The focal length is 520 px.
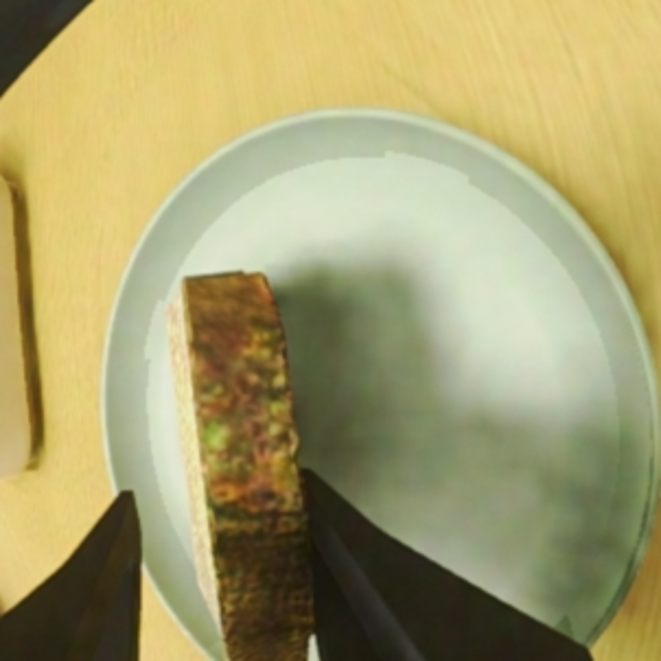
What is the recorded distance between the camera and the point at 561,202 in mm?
112

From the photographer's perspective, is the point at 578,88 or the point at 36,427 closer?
the point at 578,88

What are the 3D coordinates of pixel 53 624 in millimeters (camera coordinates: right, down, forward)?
(-34, 39, 52)

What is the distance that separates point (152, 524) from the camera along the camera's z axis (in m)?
0.208

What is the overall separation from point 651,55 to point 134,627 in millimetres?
201

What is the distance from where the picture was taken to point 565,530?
0.439 feet

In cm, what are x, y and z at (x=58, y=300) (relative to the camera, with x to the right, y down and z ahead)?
(-16.6, -2.1, 28.5)

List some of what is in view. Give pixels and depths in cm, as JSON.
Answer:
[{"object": "toast slice", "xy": [233, 370], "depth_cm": 8.9}]

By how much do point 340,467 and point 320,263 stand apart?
71mm

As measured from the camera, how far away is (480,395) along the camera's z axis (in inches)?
5.91

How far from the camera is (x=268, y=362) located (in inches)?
3.60

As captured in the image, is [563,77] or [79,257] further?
[79,257]

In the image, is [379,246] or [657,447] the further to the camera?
[379,246]

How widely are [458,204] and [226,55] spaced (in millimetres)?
130

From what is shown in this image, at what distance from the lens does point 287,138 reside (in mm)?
160

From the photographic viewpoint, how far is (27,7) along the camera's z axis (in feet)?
1.087

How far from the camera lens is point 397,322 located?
0.164 meters

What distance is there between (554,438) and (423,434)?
0.042 metres
